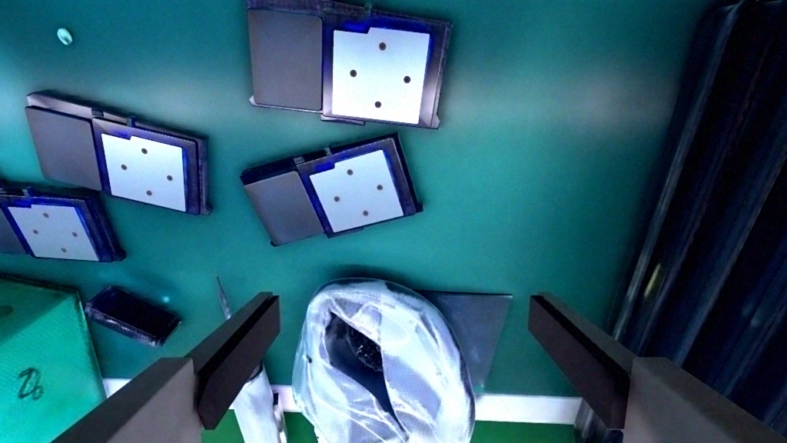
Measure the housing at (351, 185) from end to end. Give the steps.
Physical size ≈ 11.8 cm
Edge pixels: (255, 211), (409, 170)
Apparent size = √((409 − 255)² + (211 − 170)²) = 159 px
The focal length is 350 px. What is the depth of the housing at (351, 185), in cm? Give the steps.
Distance = focal length × physical size / apparent size = 350 × 11.8 / 159 = 26.0 cm
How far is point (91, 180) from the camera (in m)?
0.25
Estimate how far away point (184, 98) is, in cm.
23.6
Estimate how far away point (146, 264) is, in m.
0.30
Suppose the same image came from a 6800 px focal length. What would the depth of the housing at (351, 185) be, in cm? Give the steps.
Distance = focal length × physical size / apparent size = 6800 × 11.8 / 159 = 504.7 cm
